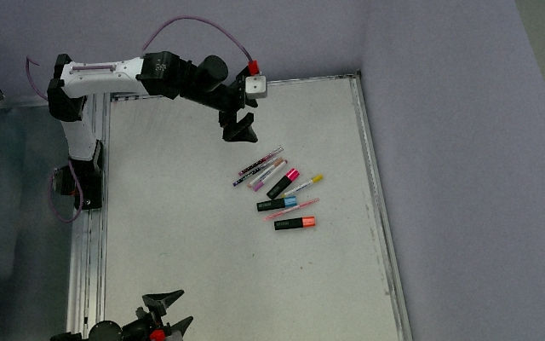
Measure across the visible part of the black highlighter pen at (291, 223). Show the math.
Real size: about 7.5 cm
Edges: (274, 225), (303, 222)
Apparent size = sqrt((303 - 274)^2 + (225 - 222)^2) = 29 px
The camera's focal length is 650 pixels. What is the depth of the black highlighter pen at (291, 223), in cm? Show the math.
Depth = focal length * real size / apparent size = 650 * 7.5 / 29 = 168.1 cm
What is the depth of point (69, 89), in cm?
134.3
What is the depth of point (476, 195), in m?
1.023
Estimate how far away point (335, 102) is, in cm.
186.9
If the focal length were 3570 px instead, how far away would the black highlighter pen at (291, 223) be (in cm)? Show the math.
Depth = focal length * real size / apparent size = 3570 * 7.5 / 29 = 923.3 cm
